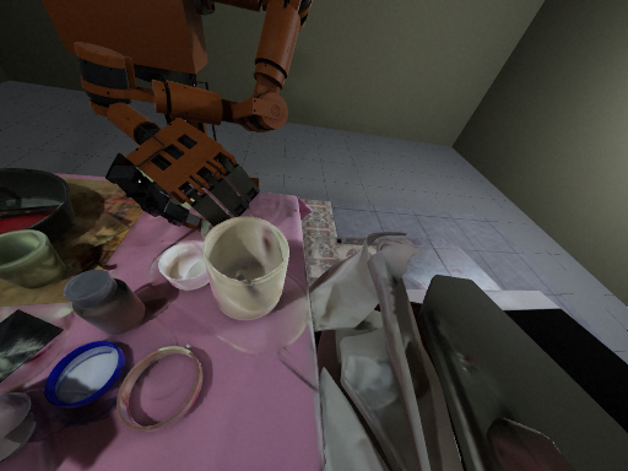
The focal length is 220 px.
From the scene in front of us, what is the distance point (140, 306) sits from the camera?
0.339 meters

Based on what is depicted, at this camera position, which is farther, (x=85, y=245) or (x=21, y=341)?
(x=85, y=245)

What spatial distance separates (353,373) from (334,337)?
0.097 metres

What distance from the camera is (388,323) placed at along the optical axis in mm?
332

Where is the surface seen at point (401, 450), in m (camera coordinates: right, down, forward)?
(0.115, 0.283, 0.287)

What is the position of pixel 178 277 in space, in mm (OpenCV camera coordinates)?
(-245, 77, 395)

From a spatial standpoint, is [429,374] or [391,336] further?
[429,374]

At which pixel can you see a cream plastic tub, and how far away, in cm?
(228, 236), 37.0 cm

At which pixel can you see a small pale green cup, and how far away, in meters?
(19, 248), 0.343 meters

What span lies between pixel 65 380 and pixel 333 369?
0.397 m

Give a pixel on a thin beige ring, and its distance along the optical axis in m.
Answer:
[123,416], 0.253 m

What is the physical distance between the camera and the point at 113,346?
12.21 inches

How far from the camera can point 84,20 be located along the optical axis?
1.678ft

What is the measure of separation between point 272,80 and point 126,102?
12.27 inches

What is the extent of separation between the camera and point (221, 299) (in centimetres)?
32.8

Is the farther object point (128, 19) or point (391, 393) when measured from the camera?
point (128, 19)

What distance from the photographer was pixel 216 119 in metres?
0.533

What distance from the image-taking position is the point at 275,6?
0.488 meters

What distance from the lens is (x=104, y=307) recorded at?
0.924 feet

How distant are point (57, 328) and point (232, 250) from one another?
0.262 meters

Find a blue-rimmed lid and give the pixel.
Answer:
(77, 379)
